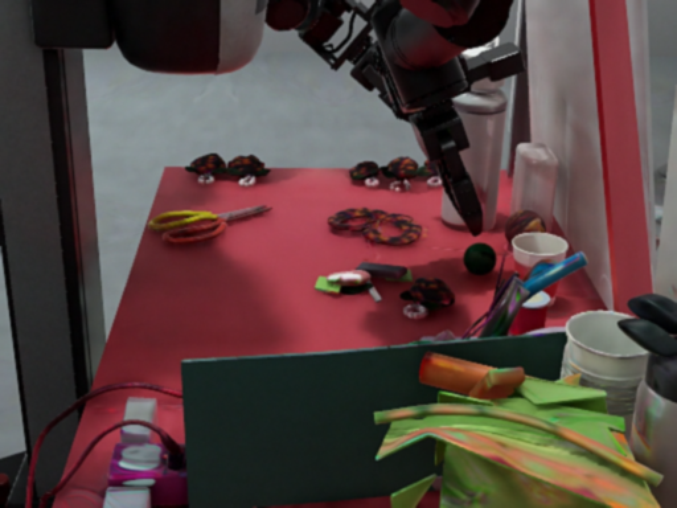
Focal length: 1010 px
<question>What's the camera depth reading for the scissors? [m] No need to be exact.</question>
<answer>1.5 m</answer>
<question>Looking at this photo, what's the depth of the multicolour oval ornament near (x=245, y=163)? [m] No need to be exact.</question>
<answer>1.7 m</answer>
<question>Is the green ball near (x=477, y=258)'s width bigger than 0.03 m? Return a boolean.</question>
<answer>true</answer>
